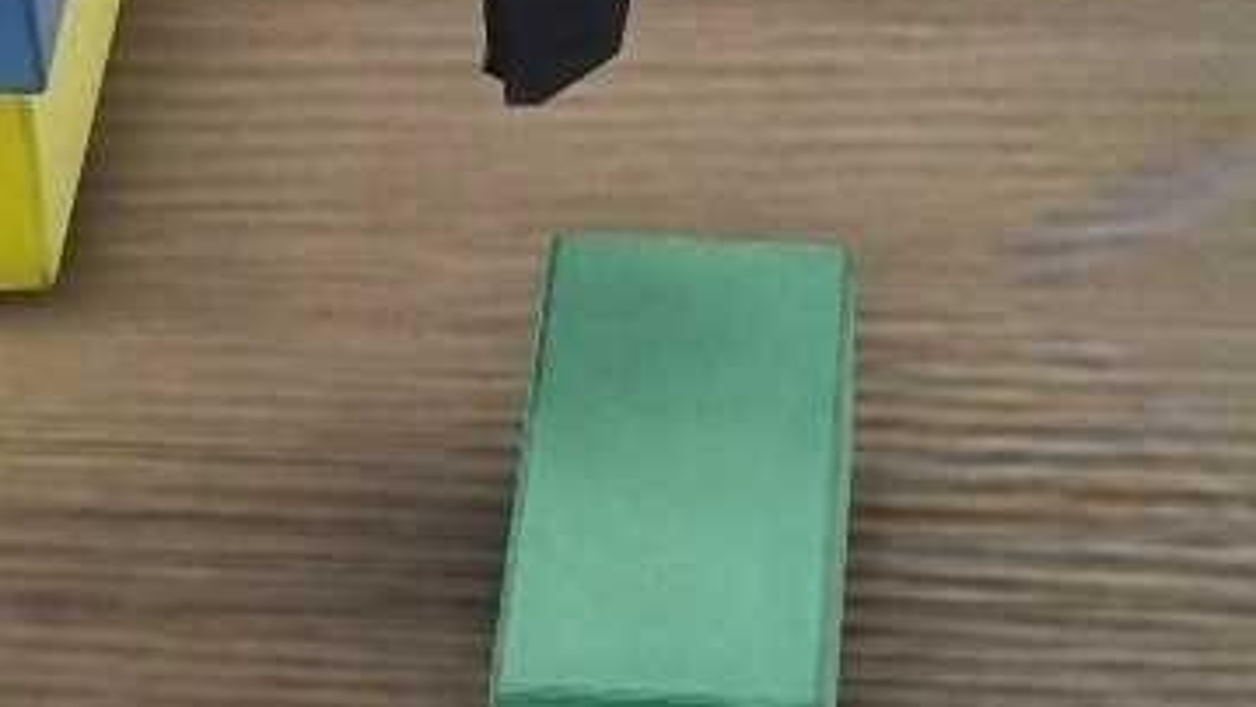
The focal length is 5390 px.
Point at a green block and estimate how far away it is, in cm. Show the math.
Pixel: (715, 509)
Endpoints: (511, 534), (845, 555)
Size in pixels = √((845 − 511)² + (555 − 534)²) = 335 px
True size ≈ 3.0 cm
Depth = focal length × true size / size in pixels = 5390 × 3.0 / 335 = 48.3 cm
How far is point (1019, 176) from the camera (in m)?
0.56
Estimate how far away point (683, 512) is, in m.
0.48
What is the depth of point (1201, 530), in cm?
51.5
